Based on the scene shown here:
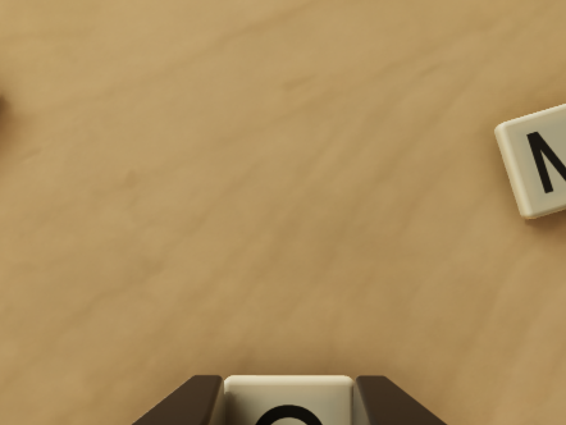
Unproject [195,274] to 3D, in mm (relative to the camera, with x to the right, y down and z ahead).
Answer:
(-17, 12, 110)

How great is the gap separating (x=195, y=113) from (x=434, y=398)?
7.1cm

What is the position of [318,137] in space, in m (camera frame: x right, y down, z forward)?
(0.007, -0.014, 0.111)

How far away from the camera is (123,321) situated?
0.361 ft

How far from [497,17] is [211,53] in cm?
5.5

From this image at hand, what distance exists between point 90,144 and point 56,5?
28 millimetres

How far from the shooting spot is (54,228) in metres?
0.111

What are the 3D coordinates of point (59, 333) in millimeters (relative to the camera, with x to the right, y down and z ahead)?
(-42, 23, 110)

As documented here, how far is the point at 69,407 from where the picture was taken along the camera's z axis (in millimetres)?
109

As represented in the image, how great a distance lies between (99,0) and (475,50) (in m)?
0.073

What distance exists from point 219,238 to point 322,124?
0.096ft

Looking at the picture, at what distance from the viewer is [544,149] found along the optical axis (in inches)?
4.19

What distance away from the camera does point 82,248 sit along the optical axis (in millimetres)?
111

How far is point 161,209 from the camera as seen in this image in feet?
0.365

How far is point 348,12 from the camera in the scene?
0.370 ft

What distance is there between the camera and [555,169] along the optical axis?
106 millimetres

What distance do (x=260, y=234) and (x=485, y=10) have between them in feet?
0.200

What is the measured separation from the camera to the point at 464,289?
109 millimetres
